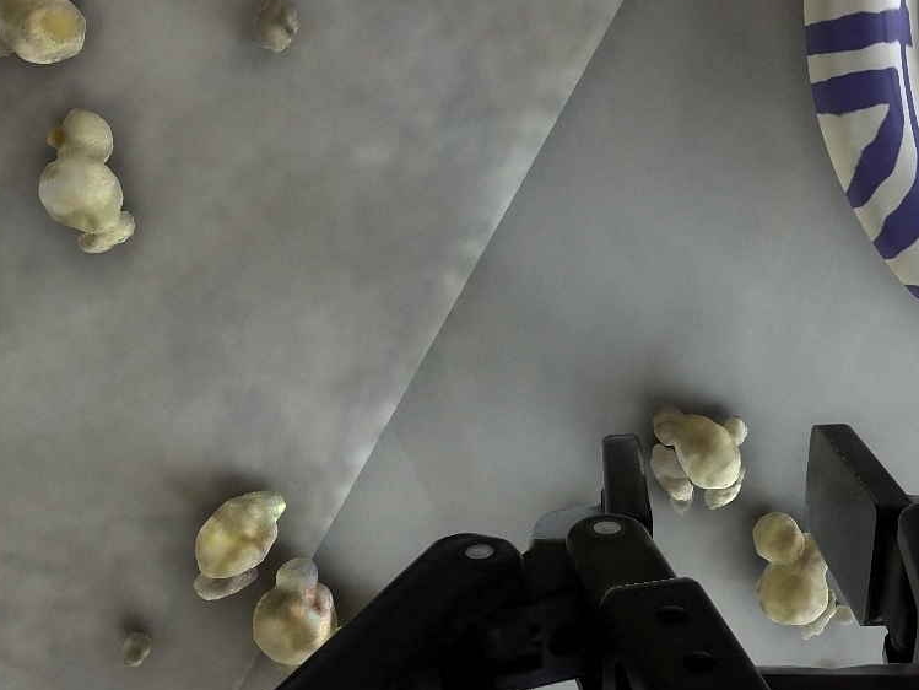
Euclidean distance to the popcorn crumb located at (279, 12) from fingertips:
12cm.
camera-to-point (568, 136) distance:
17cm.
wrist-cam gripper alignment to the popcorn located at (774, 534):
2cm right and 2cm down.
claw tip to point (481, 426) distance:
6cm.
